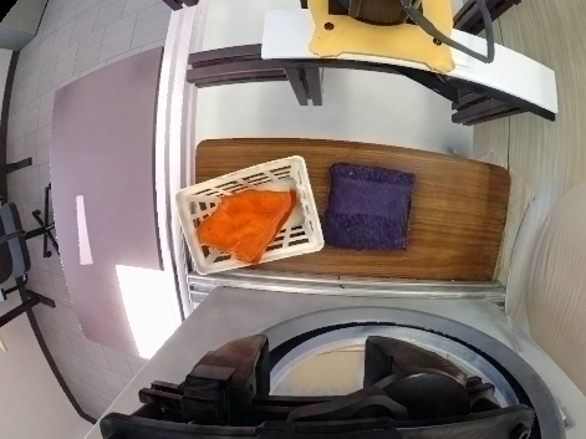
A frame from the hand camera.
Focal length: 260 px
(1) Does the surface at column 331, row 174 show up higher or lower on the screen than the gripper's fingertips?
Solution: higher
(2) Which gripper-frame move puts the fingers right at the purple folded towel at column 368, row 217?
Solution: right: 6.9 centimetres, then up: 10.6 centimetres, then forward: 19.0 centimetres
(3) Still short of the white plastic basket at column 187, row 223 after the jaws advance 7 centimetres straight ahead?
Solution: yes
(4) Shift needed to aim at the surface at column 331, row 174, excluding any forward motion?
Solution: right: 2.4 centimetres, then up: 15.3 centimetres
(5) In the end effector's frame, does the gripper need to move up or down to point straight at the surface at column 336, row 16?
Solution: up
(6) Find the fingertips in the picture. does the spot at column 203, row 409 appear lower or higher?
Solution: lower
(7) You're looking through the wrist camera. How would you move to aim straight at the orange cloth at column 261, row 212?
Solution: left: 6.0 centimetres, then up: 11.4 centimetres
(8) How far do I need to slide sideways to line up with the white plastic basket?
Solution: left: 14.2 centimetres
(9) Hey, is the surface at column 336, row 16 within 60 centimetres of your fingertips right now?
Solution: yes
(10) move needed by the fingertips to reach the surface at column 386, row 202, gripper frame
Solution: right: 8.9 centimetres, then up: 12.3 centimetres, then forward: 18.3 centimetres
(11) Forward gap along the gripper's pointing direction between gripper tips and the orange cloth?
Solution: 20.0 centimetres
